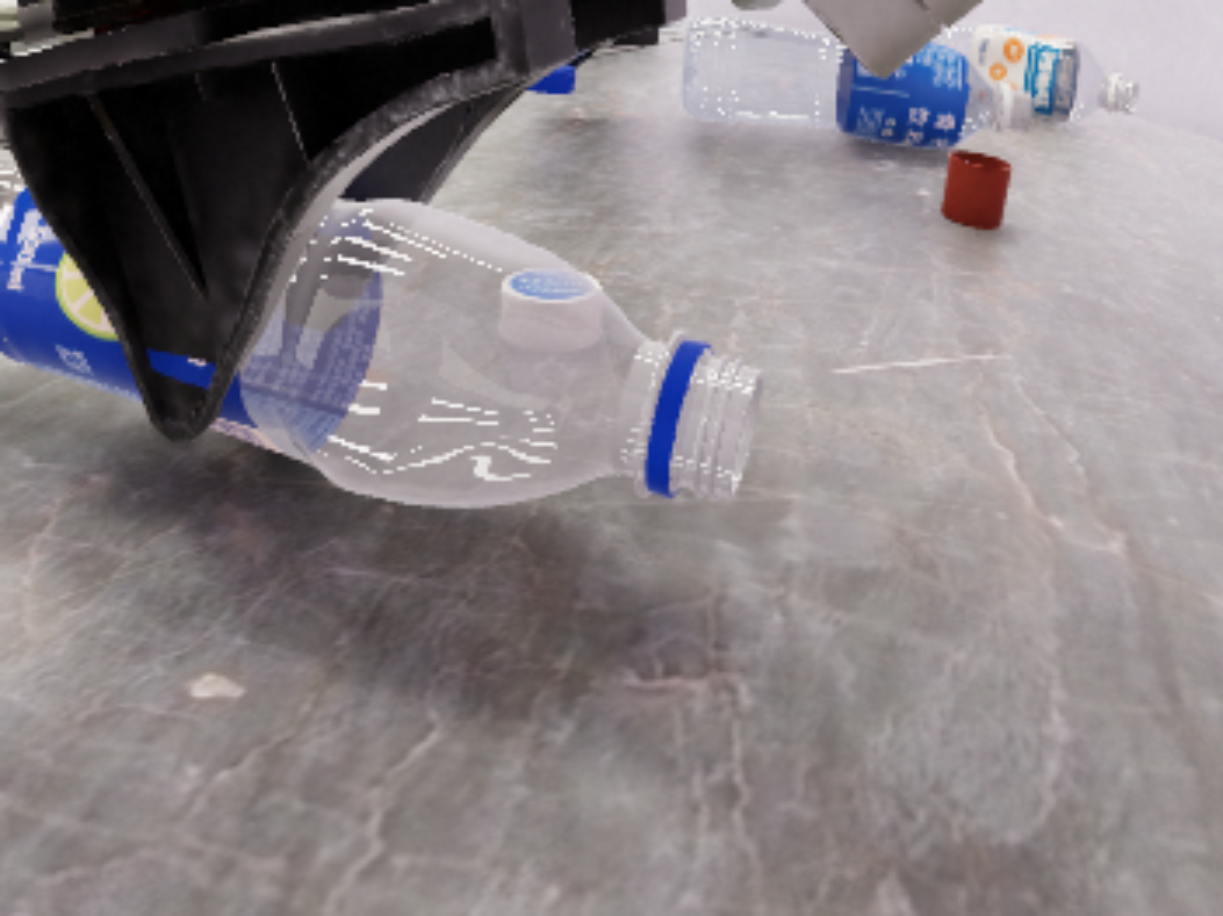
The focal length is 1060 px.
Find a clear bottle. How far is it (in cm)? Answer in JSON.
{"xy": [531, 381], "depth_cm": 18.4}
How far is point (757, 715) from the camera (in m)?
0.178
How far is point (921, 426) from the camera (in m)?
0.269
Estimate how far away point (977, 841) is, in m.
0.152
